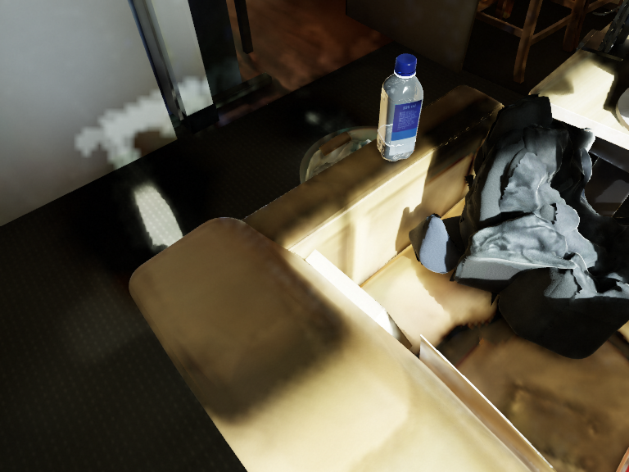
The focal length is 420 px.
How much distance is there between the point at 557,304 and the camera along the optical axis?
2.169 ft

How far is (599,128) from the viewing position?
2.407 feet

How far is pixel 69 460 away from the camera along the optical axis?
3.662 feet

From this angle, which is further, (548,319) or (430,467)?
(548,319)

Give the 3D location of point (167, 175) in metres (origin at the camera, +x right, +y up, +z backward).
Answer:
(-0.614, 0.251, -1.765)

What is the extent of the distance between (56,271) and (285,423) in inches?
56.80

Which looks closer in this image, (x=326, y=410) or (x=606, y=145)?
(x=326, y=410)

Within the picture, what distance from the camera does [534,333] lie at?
71.6 cm

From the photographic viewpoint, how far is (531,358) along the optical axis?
0.76 metres

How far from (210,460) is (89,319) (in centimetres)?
61.1

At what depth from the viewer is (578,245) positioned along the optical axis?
25.98 inches

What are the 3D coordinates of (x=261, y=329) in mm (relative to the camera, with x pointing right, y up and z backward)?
(-50, -88, -399)

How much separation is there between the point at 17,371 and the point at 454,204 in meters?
1.35

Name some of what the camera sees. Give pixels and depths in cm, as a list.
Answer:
- water bottle [403,98]: 65.2 cm
- dark crumpled garment [540,256]: 65.6 cm

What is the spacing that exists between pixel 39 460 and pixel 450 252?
1.18 meters

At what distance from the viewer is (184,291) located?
43.4 cm

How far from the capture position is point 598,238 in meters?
0.70

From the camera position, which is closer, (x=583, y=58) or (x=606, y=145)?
(x=606, y=145)
